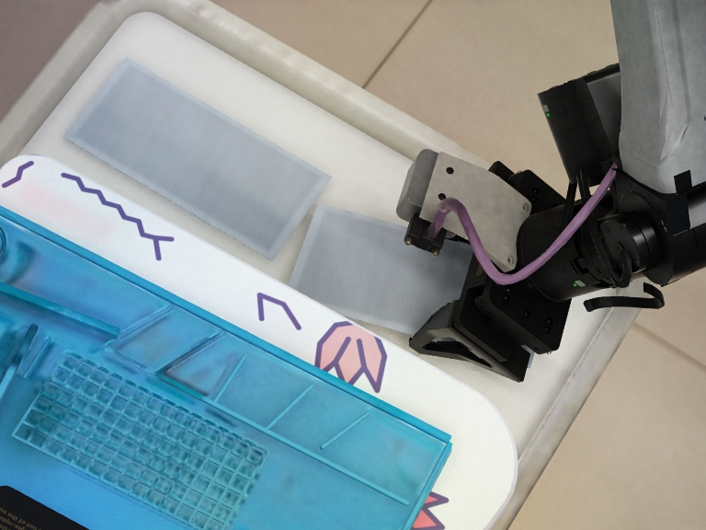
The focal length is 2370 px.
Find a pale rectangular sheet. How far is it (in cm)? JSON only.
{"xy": [128, 119], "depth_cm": 160.6}
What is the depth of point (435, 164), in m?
1.469
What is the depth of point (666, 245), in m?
1.325
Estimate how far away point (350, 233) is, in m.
1.570
